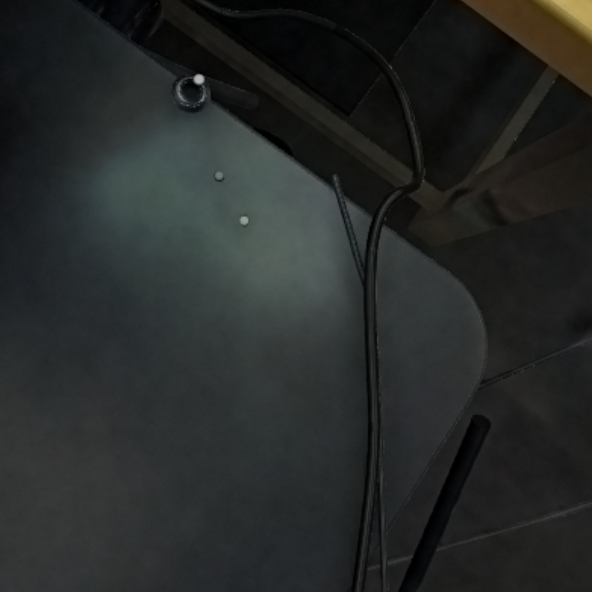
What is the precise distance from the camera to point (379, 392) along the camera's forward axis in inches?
6.99

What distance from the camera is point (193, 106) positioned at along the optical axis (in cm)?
17.3

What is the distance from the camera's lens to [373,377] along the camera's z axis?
177 millimetres

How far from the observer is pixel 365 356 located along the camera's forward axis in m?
0.178

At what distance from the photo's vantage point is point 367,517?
177mm

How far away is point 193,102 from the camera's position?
17.3 cm

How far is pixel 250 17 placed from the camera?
22.4cm

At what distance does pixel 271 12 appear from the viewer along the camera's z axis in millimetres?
220

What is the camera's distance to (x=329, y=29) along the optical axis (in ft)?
0.686
